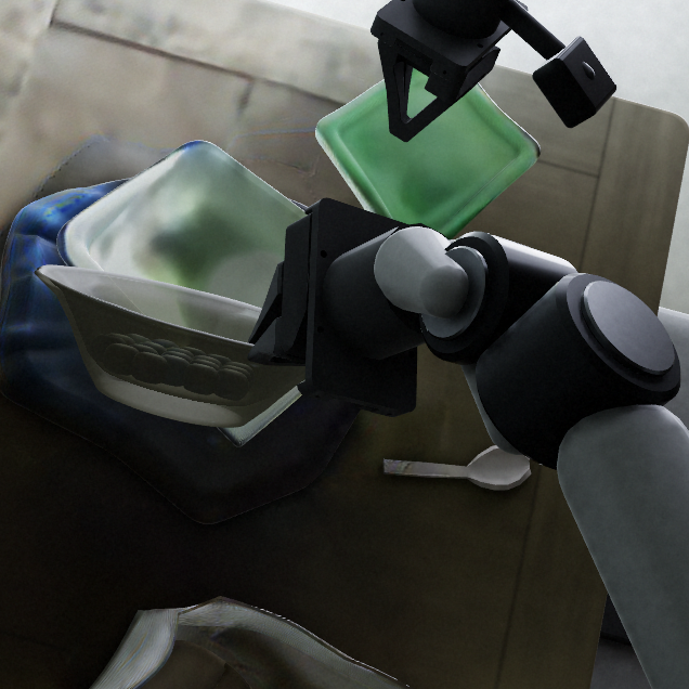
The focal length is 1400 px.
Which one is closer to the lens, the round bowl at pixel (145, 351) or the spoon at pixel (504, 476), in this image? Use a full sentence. Between the spoon at pixel (504, 476) and the round bowl at pixel (145, 351), the nearer to the camera turns out to be the round bowl.
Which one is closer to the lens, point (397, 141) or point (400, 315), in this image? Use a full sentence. Between point (400, 315) and point (397, 141), the nearer to the camera turns out to be point (400, 315).
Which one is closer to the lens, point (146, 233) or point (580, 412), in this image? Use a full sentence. Between point (580, 412) and point (146, 233), the nearer to the camera turns out to be point (580, 412).
